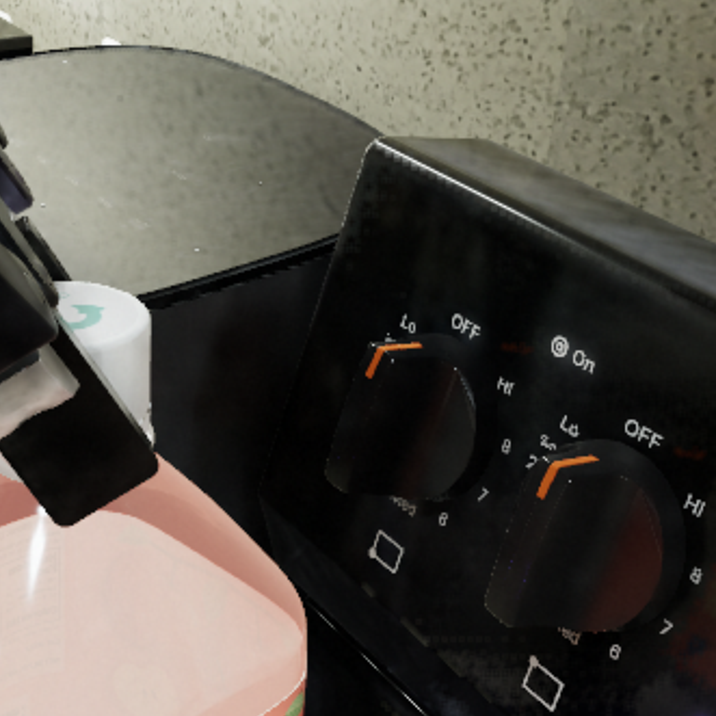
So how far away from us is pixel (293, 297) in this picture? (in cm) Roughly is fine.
50 centimeters

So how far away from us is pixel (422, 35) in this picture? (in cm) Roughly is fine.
60 centimeters

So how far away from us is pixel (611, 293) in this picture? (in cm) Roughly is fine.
40 centimeters

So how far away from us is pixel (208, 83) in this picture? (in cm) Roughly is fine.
64 centimeters

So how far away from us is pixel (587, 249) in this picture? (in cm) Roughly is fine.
41 centimeters

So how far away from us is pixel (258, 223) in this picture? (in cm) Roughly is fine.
51 centimeters

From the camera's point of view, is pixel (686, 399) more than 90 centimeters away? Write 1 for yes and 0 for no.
0

